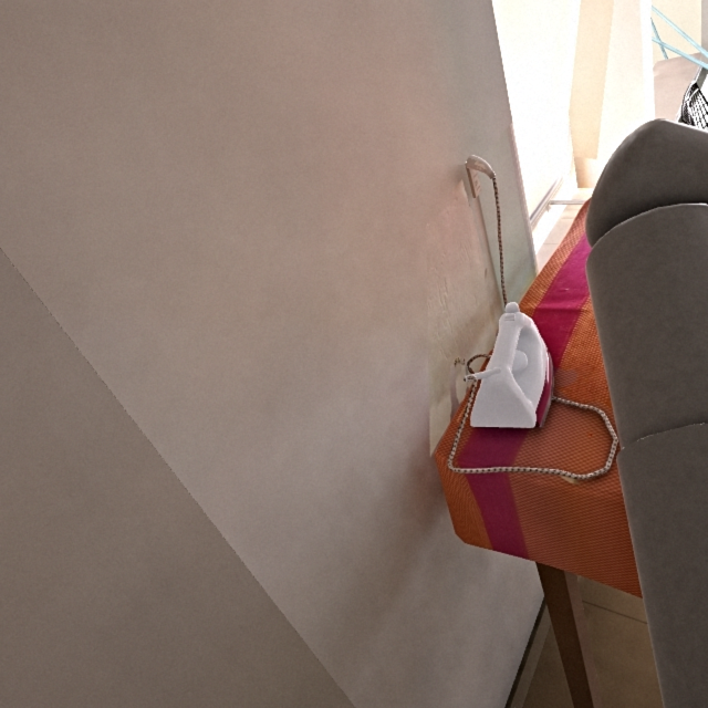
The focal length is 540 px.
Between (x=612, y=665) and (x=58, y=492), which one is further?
(x=612, y=665)

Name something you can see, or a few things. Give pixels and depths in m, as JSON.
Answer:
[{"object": "white iron cord", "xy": [480, 471], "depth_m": 0.666}]

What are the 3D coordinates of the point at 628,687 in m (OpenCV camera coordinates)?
(0.666, 0.808, 1.313)

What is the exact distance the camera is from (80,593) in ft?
1.45

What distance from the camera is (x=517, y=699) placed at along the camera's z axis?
1.31 meters

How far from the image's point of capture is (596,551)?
0.72 metres

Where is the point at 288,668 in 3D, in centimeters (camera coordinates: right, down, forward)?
(-8.0, 38.0, 65.5)

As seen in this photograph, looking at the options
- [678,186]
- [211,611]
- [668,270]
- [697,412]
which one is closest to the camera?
[697,412]

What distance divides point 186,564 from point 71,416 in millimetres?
193

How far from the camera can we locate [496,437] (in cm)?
77.6

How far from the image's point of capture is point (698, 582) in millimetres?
219

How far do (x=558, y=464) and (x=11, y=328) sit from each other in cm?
62.2

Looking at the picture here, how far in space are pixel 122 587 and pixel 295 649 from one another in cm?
28.1

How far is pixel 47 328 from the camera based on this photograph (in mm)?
405

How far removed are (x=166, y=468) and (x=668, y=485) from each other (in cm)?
40.7

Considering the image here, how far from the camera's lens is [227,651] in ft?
1.89

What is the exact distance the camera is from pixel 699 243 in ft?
0.91

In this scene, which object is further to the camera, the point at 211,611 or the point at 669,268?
the point at 211,611
